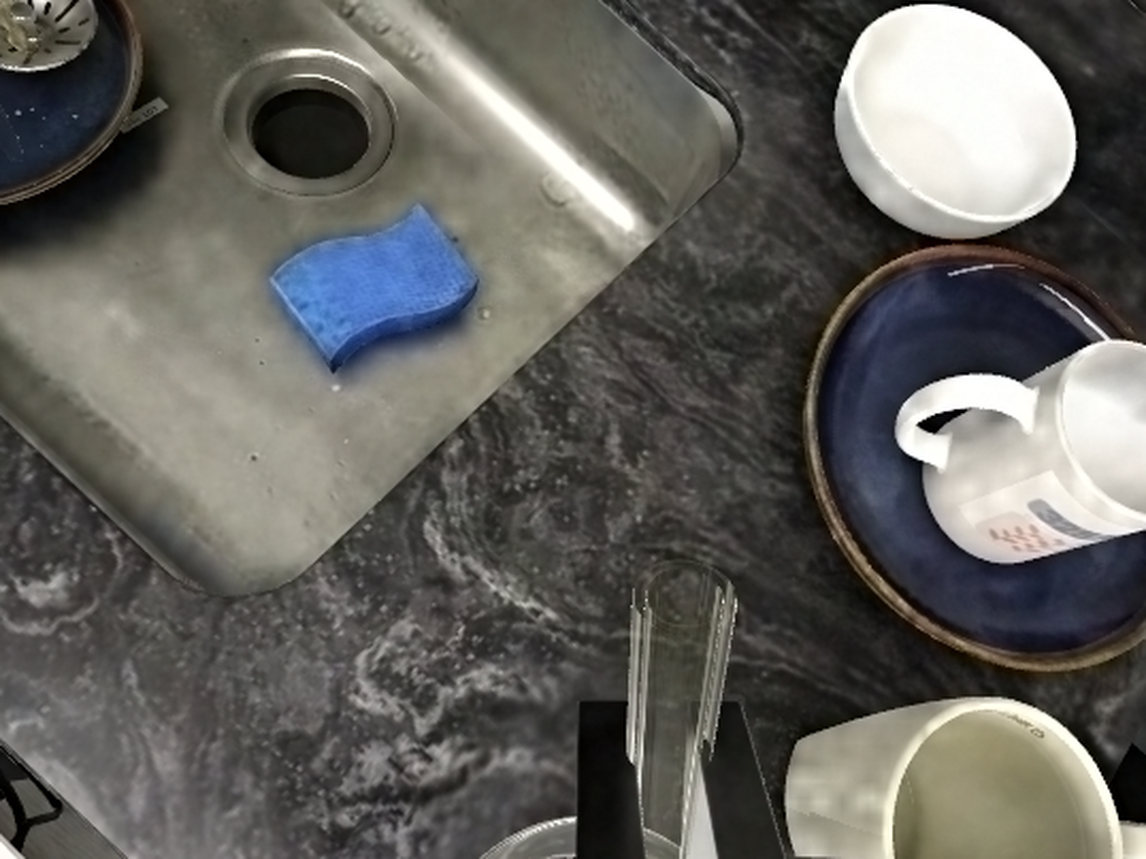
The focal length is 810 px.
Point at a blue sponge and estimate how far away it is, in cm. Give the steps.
Location: (412, 290)
Opposite edges: (296, 322), (453, 247)
Span in the image = sqrt((453 - 296)^2 + (322 - 247)^2) = 174 px
Actual span: about 11.5 cm
Depth = focal length * actual span / span in the image = 810 * 11.5 / 174 = 53.5 cm
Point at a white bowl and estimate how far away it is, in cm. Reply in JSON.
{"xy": [948, 111], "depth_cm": 49.2}
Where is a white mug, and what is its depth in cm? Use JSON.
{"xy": [1093, 438], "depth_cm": 40.4}
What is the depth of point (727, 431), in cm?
41.9
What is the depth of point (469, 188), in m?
0.590
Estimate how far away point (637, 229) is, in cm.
59.2
